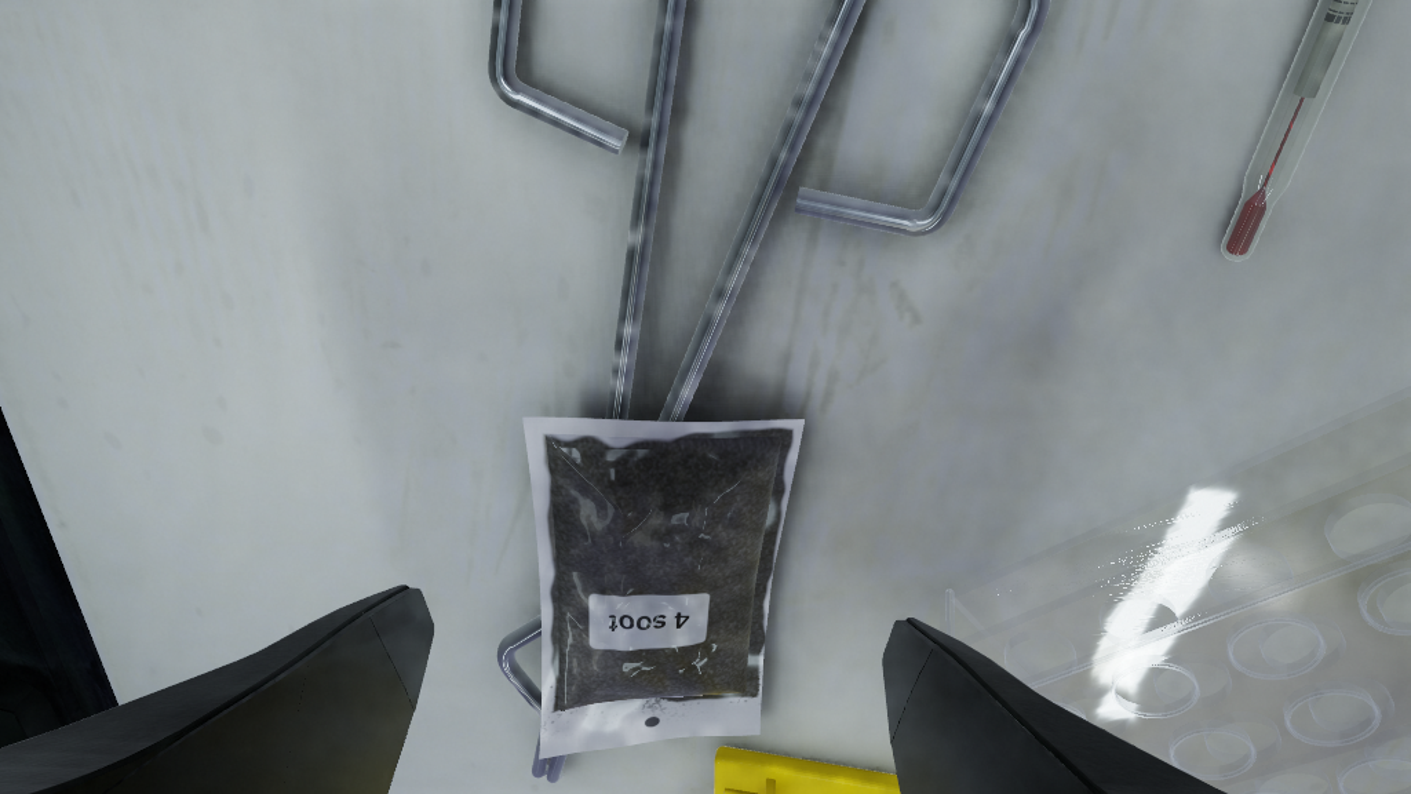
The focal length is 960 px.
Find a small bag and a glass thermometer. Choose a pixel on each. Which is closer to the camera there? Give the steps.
Small bag: pixel (644, 560), depth ~ 19.0 cm
Glass thermometer: pixel (1344, 19), depth ~ 12.7 cm
Compare the depths: 12.7 < 19.0
Closer to the camera: glass thermometer
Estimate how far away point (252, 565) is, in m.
0.246
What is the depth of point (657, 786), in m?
0.267
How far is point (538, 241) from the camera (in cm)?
17.6
